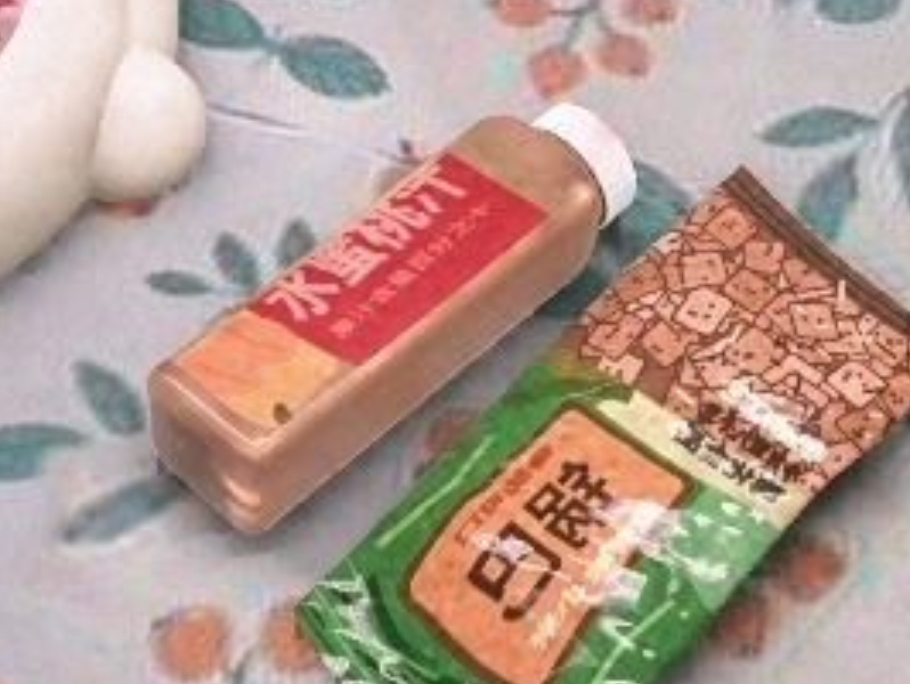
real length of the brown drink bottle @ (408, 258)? 0.150 m
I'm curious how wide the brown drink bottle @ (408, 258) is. 0.055 m
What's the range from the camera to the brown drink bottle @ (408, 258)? 0.819 m
